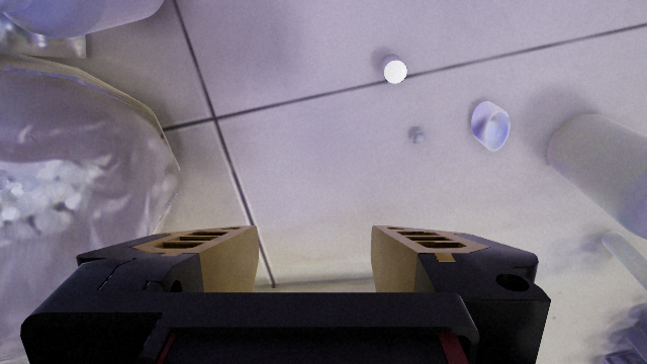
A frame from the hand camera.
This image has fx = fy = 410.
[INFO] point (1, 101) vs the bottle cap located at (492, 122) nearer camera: point (1, 101)
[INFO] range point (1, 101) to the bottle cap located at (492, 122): 12.4in
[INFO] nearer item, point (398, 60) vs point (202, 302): point (202, 302)
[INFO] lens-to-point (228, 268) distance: 4.4in
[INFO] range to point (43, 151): 8.5in
